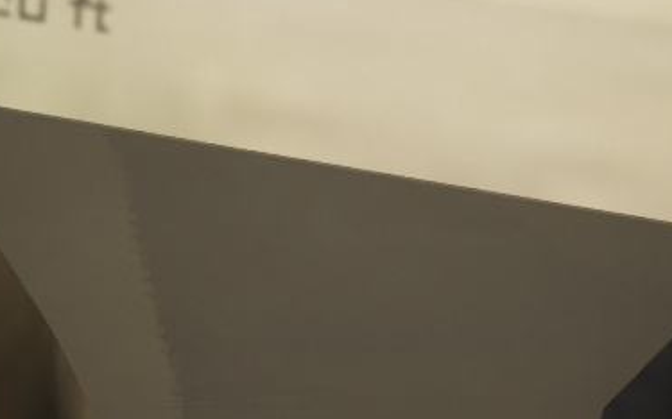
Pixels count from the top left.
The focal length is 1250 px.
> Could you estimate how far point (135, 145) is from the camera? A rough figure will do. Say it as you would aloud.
seventeen centimetres
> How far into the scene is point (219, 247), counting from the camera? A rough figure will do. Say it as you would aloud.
eighteen centimetres
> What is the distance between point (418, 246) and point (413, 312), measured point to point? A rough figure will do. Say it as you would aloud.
one centimetre
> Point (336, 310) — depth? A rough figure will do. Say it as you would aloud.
eighteen centimetres
